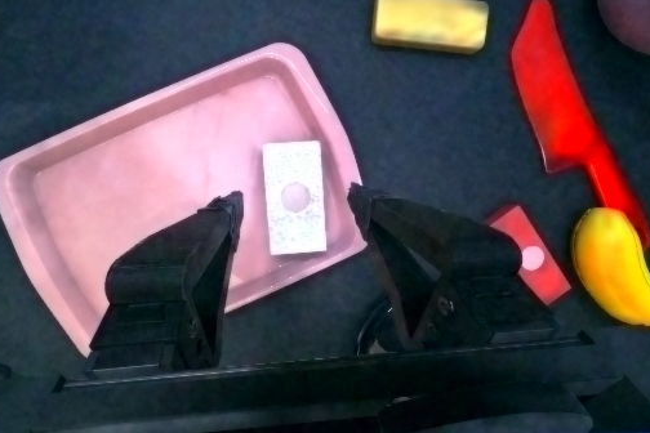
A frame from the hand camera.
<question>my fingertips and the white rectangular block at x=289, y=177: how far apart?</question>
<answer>Around 31 millimeters, I'd say.</answer>
